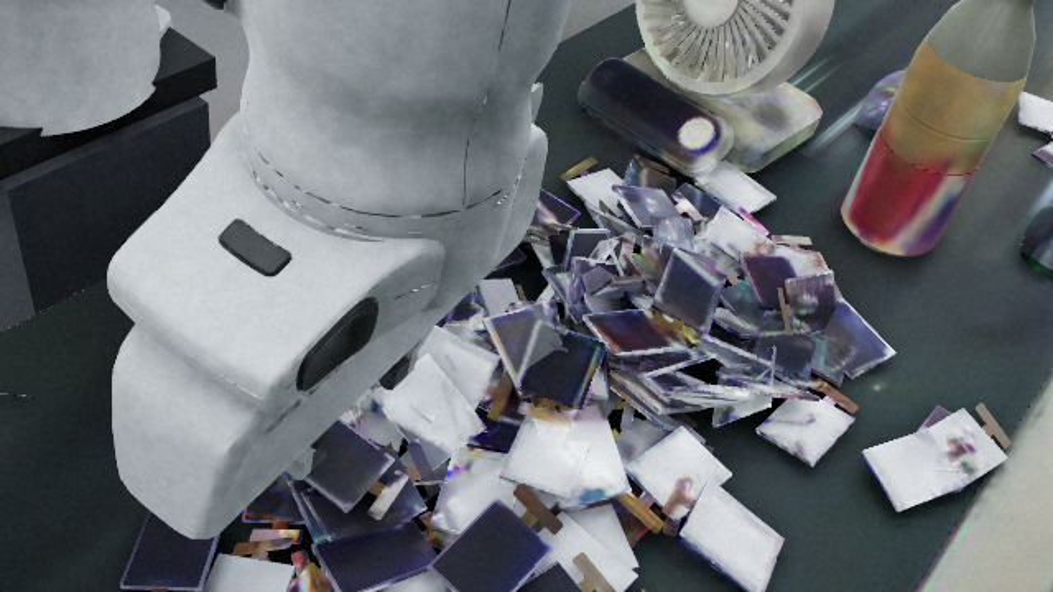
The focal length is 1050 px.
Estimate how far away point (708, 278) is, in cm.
58.4
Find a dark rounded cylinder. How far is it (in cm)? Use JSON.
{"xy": [668, 130], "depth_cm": 69.9}
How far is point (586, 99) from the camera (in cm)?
73.2
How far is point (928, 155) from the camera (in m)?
0.622
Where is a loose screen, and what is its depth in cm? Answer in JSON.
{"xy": [347, 474], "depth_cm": 46.7}
